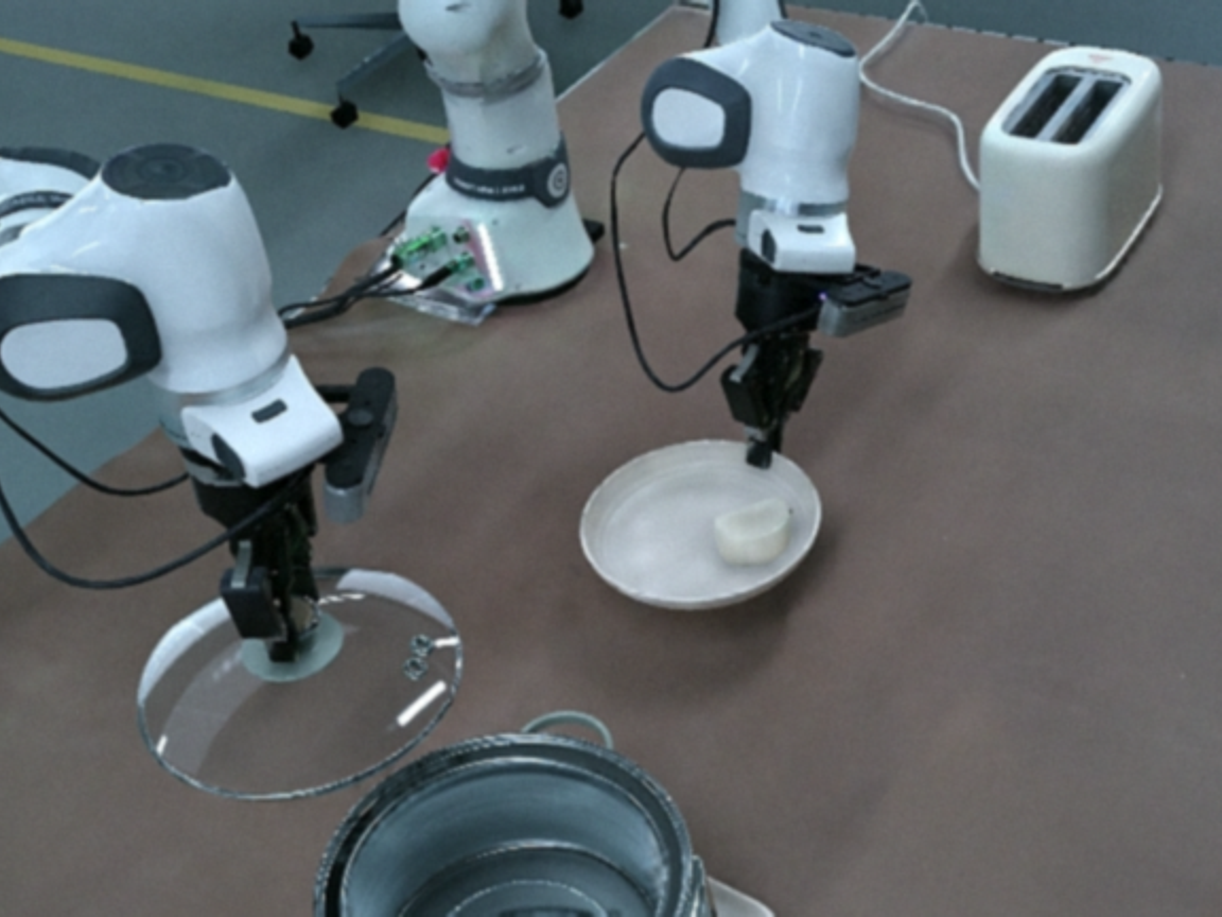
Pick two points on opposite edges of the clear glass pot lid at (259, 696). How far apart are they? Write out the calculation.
Actual size ~ 22.4 cm
Opposite edges: (140, 733), (460, 636)
Apparent size = sqrt((460 - 140)**2 + (733 - 636)**2) = 334 px
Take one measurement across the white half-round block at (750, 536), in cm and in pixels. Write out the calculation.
Actual size ~ 6.2 cm
Opposite edges: (718, 547), (790, 523)
Apparent size = sqrt((790 - 718)**2 + (547 - 523)**2) = 76 px
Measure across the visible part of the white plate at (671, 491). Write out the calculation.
Actual size ~ 19.9 cm
Opposite edges: (581, 544), (820, 505)
Apparent size = sqrt((820 - 581)**2 + (544 - 505)**2) = 242 px
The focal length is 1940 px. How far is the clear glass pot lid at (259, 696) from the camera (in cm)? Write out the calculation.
Depth = focal length * actual size / apparent size = 1940 * 22.4 / 334 = 130.1 cm
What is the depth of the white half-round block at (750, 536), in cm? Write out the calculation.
Depth = focal length * actual size / apparent size = 1940 * 6.2 / 76 = 158.3 cm
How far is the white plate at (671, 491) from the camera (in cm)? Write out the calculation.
Depth = focal length * actual size / apparent size = 1940 * 19.9 / 242 = 159.5 cm
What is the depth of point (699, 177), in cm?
218.7
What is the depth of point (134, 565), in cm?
177.0
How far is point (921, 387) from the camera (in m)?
1.824
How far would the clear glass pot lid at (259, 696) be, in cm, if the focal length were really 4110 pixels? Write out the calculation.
Depth = focal length * actual size / apparent size = 4110 * 22.4 / 334 = 275.6 cm
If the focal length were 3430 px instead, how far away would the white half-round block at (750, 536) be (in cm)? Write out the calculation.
Depth = focal length * actual size / apparent size = 3430 * 6.2 / 76 = 279.8 cm
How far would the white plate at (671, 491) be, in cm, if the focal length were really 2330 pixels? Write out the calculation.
Depth = focal length * actual size / apparent size = 2330 * 19.9 / 242 = 191.6 cm
